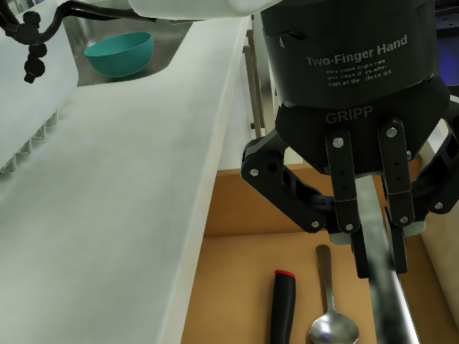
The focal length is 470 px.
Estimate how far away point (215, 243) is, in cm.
60.2
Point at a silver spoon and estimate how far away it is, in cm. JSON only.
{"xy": [329, 326], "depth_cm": 46.3}
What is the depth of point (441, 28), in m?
0.612
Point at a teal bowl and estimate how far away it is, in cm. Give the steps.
Location: (114, 57)
Edge pixels: (89, 64), (153, 48)
Span in the image = √((153 - 89)² + (64 - 48)²) = 66 px
Real span ≈ 15.4 cm
Distance = focal length · real span / span in the image = 470 · 15.4 / 66 = 109.7 cm
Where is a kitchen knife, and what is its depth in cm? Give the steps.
Location: (285, 288)
Edge pixels: (271, 306), (294, 308)
Span in the image = √((294 - 271)² + (308 - 306)²) = 23 px
Real span ≈ 2.3 cm
Distance = focal length · real span / span in the image = 470 · 2.3 / 23 = 47.0 cm
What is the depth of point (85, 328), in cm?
29.0
